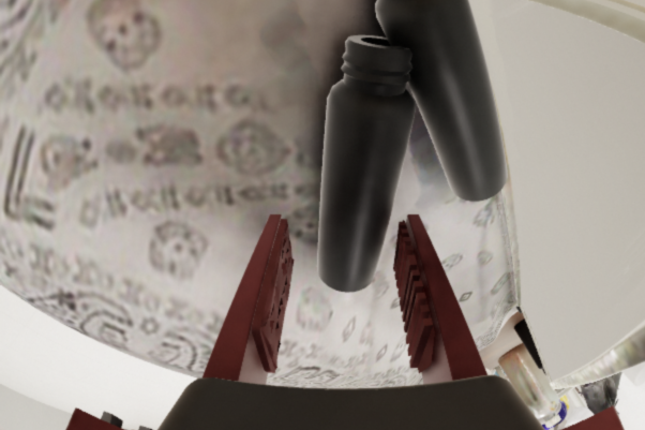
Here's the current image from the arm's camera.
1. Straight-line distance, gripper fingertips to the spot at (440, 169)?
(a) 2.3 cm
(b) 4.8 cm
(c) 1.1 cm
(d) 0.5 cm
b
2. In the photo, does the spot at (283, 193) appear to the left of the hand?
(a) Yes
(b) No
a
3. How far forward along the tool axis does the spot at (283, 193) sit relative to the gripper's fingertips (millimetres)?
9 mm
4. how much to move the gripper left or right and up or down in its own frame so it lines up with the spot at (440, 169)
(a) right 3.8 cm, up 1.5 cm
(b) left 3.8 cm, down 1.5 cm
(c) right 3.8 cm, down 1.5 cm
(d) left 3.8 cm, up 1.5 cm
a
